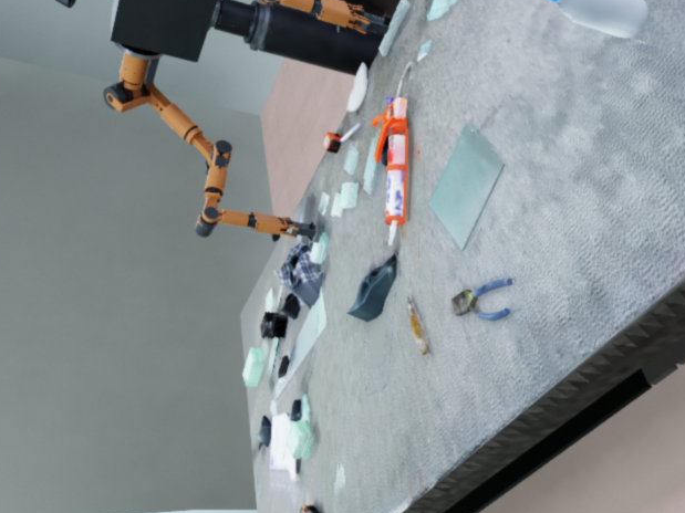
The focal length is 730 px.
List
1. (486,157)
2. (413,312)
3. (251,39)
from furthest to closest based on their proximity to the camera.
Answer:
(251,39) → (413,312) → (486,157)

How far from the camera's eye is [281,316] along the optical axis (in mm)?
2530

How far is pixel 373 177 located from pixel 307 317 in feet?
1.86

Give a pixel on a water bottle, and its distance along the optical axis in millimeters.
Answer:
(626,17), 1175 millimeters

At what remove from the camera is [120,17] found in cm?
216.8

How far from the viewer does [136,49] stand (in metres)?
2.29

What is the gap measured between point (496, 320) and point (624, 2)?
606mm

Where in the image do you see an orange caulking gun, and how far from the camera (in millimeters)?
(394,173), 1846 millimeters

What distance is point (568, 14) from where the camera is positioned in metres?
1.16

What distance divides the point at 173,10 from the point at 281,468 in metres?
1.46

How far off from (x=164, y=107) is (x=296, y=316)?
83.5 centimetres

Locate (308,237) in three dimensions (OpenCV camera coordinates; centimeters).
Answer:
(-11.1, -6.3, 237.6)

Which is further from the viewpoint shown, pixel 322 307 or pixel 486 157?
pixel 322 307

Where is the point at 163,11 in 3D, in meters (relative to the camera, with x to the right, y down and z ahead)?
(-0.530, -0.724, 2.177)

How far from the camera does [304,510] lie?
2.09 meters

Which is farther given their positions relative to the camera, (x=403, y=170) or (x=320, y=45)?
(x=320, y=45)

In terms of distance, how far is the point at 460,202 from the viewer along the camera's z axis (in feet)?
5.30

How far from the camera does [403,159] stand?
1857 mm

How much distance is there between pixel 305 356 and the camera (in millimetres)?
2322

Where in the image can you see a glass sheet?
[463,195]
